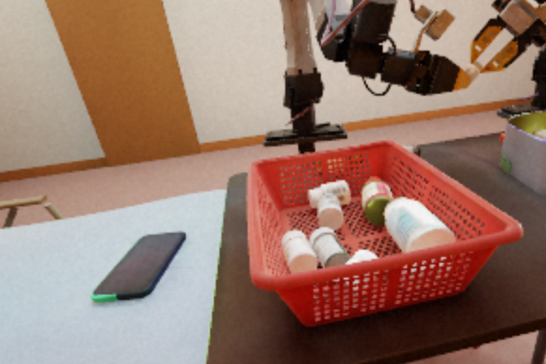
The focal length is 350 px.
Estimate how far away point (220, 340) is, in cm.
31.1
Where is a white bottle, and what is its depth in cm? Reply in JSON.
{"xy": [293, 242], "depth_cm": 37.9}
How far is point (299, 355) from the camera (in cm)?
28.8
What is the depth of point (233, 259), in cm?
42.6
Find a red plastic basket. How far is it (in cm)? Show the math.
Pixel: (498, 227)
Opposite edges: (249, 248), (499, 210)
Span in pixels = sqrt((499 - 249)^2 + (248 - 210)^2) = 253 px
Physical span ≈ 22.6 cm
Distance = focal length * physical span / span in pixels = 350 * 22.6 / 253 = 31.3 cm
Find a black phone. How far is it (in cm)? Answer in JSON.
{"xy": [145, 271], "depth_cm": 44.9}
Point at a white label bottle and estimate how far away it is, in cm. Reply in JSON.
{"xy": [331, 212], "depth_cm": 44.3}
